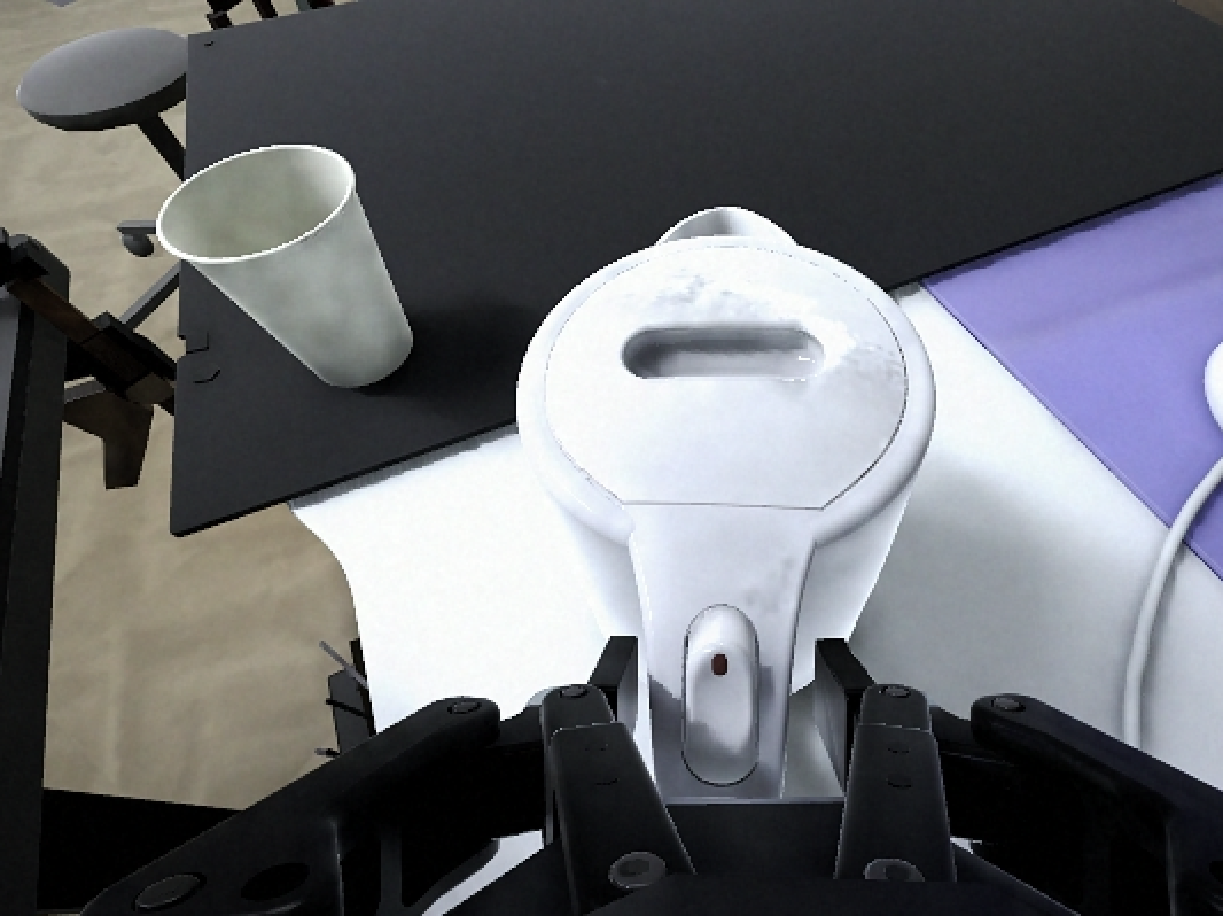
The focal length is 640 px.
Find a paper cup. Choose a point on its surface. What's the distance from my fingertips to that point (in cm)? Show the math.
Where the fingertips would meet: pixel (726, 675), depth ≈ 16.5 cm
Paper cup: pixel (306, 262), depth ≈ 30.2 cm
Ahead = object depth - fingertip depth = 30.2 - 16.5 = 13.7 cm
Right of the fingertips ≈ -19.4 cm
Down from the fingertips ≈ -14.9 cm
Total distance = √(ahead² + right² + down²) = √(13.7² + (-19.4)² + (-14.9)²) = 28.0 cm
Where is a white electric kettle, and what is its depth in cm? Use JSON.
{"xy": [680, 522], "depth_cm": 15.9}
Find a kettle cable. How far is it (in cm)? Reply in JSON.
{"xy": [1136, 676], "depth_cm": 27.5}
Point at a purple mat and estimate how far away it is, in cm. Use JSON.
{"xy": [1143, 311], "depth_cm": 40.4}
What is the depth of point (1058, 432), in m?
0.360
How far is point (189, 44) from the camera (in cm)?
62.6
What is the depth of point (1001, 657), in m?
0.294
